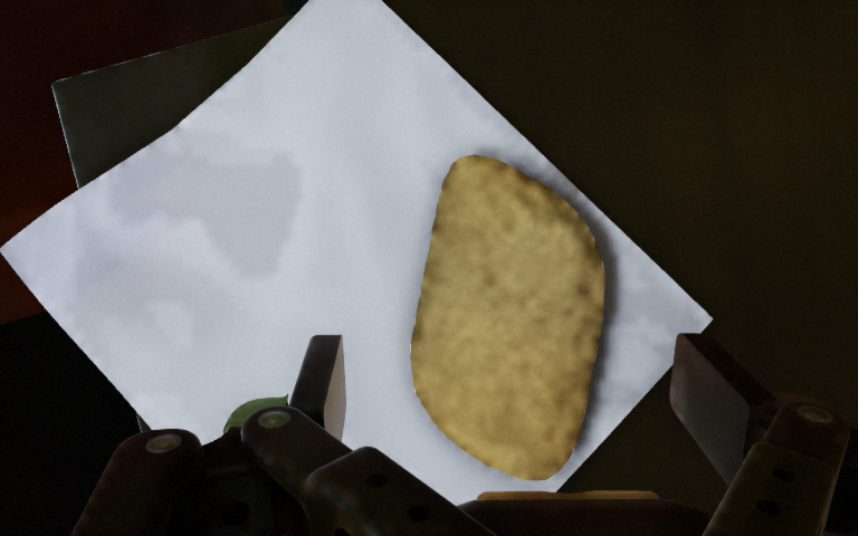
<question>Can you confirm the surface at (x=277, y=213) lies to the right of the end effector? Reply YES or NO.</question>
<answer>NO</answer>
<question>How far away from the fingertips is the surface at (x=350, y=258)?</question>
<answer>7.0 centimeters</answer>
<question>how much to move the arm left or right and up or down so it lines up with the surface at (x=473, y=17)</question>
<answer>0.2 centimeters to the left and 8.9 centimeters up</answer>
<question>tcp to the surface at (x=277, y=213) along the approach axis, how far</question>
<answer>5.6 centimeters</answer>
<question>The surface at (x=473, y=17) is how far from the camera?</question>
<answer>23.0 centimeters</answer>
